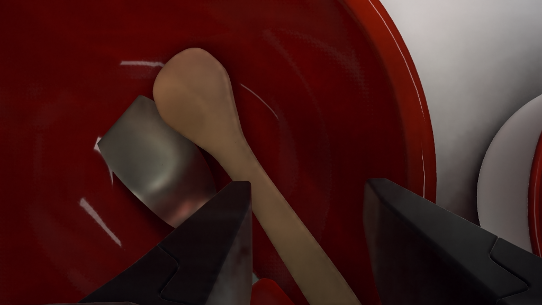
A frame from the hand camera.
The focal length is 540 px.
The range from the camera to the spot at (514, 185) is 138 millimetres.
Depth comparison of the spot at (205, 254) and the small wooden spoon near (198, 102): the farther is the small wooden spoon near (198, 102).
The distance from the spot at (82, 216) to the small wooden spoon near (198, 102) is 62 millimetres.
